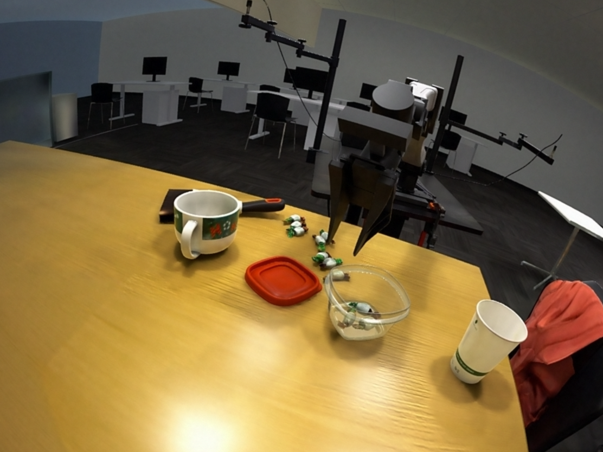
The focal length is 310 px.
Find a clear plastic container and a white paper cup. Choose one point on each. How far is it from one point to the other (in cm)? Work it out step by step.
Clear plastic container: pixel (360, 287), depth ~ 49.4 cm
White paper cup: pixel (481, 346), depth ~ 35.9 cm
Difference in the image plane ~ 16.3 cm
Depth difference = 49.4 - 35.9 = 13.5 cm
Total distance = sqrt(difference in the image plane**2 + depth difference**2) = sqrt(16.3**2 + 13.5**2) = 21.2 cm
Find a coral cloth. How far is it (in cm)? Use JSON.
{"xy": [549, 335], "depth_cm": 53.3}
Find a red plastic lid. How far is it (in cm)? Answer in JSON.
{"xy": [284, 275], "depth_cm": 54.1}
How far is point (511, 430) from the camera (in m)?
0.32
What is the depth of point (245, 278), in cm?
51.8
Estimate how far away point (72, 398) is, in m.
0.27
